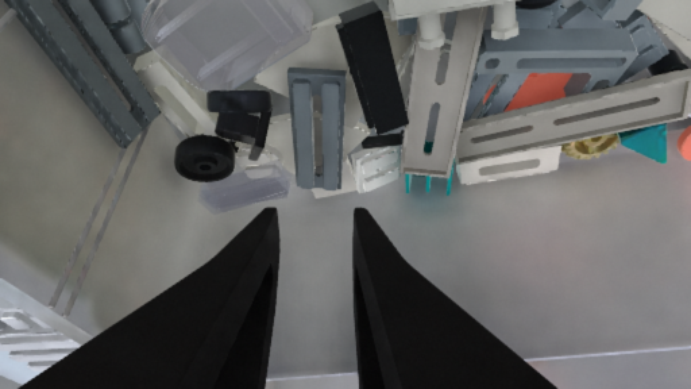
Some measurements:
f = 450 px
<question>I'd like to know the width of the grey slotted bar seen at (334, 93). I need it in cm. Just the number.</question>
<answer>1.6</answer>
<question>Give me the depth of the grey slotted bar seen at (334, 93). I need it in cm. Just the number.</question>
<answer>12.2</answer>
